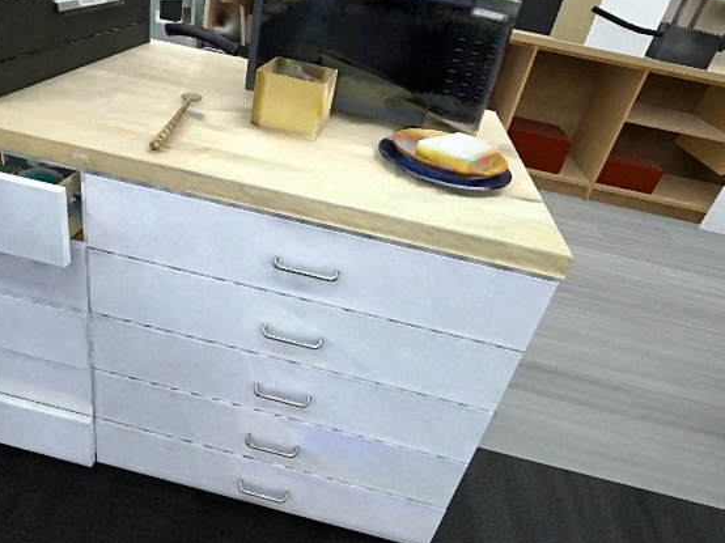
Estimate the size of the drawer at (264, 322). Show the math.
Physical size ≈ 75.8 cm
Edges: (89, 280), (510, 381)
Size in the image = √((510 − 89)² + (381 − 280)²) = 433 px
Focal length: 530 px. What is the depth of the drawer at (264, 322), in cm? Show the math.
Distance from the camera = focal length × physical size ÷ size in the image = 530 × 75.8 ÷ 433 = 92.8 cm
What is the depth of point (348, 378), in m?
0.957
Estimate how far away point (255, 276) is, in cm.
88.4
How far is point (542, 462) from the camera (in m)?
1.557
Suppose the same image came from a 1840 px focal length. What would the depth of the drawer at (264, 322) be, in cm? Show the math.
Distance from the camera = focal length × physical size ÷ size in the image = 1840 × 75.8 ÷ 433 = 322.1 cm
